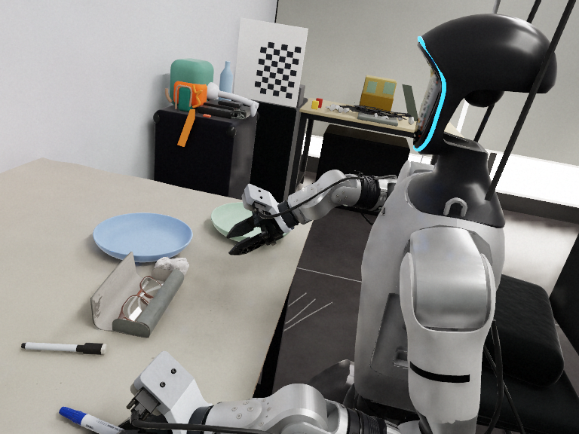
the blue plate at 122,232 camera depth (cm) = 93.2
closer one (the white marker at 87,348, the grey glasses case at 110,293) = white marker
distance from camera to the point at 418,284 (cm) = 38.5
